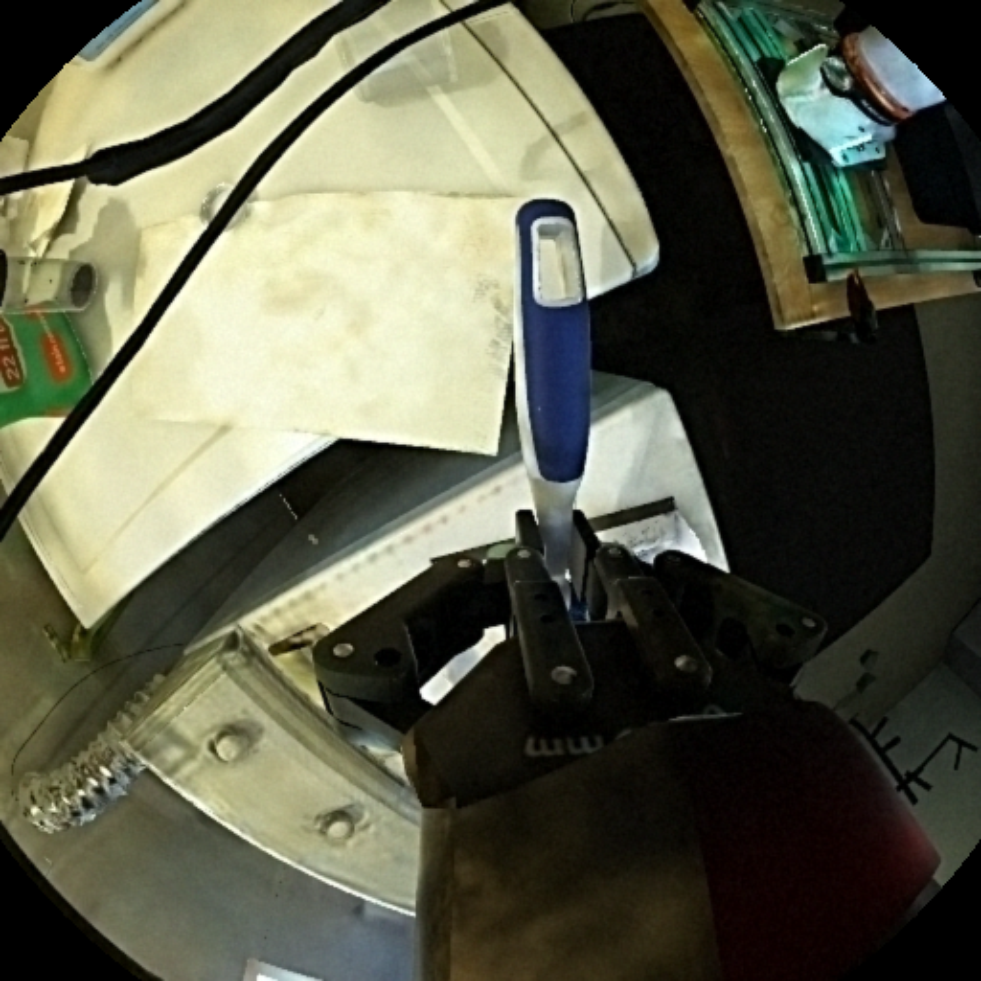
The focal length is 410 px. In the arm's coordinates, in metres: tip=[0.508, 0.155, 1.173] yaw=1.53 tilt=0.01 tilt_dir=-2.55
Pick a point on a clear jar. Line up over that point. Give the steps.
Clear jar: pixel (81, 284)
Spot straight below the gripper: (492, 377)
Offset right in the image ≈ -0.337 m
Offset up in the image ≈ 0.156 m
Image right, in the arm's axes = (cos(yaw), sin(yaw)) = (cos(1.53), sin(1.53)) = (0.041, 0.999)
Image up, in the arm's axes = (-sin(yaw), cos(yaw)) = (-0.999, 0.041)
Move = offset right · image right + offset up · image up = -0.337 · (0.041, 0.999) + 0.156 · (-0.999, 0.041) = (-0.170, -0.330) m
New position = tip + move = (0.508, 0.155) + (-0.170, -0.330) = (0.338, -0.175) m
Distance to move = √((-0.170)² + (-0.330)²) = 0.371 m
Lined up before moving (within 0.02 m)? 0.371 ≥ 0.02, so no
